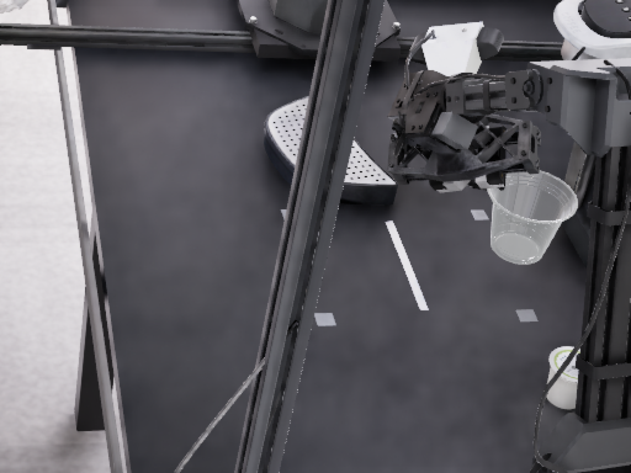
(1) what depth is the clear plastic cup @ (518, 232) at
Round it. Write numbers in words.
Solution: one hundred forty-nine centimetres
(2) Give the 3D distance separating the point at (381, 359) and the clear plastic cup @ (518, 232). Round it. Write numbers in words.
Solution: twenty-one centimetres
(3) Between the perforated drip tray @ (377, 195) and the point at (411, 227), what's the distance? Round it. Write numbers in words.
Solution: five centimetres
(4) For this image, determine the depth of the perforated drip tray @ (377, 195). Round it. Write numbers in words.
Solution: one hundred sixty centimetres
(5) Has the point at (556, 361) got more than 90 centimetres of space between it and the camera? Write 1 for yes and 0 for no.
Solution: 1
